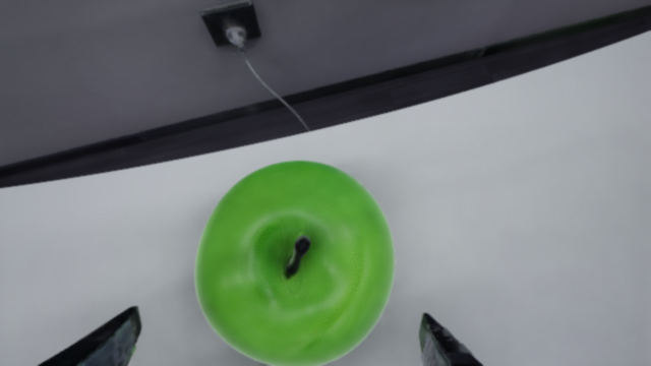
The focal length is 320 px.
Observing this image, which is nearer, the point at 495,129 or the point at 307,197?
the point at 307,197

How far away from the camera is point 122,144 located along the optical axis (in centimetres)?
84.6

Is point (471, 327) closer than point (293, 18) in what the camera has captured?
Yes

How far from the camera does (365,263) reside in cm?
10.6

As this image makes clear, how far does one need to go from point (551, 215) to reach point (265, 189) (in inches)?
6.55

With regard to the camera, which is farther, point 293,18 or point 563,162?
point 293,18

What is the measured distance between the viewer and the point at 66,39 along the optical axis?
1.576ft

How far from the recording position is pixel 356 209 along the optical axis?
10.9 centimetres

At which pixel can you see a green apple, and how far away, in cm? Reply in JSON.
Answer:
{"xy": [273, 281], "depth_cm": 10.5}

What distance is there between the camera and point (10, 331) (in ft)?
0.528

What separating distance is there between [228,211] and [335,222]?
1.44 inches

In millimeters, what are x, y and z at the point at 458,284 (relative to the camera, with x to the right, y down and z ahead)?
(72, 55, 171)

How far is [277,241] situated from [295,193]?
0.017 metres

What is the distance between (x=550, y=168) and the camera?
7.31 inches

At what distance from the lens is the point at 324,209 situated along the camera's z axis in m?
0.106

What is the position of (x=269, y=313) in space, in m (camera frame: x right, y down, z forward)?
(-0.018, 0.042, 0.102)

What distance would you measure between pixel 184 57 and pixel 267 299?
0.610 m

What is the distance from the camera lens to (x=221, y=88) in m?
0.726
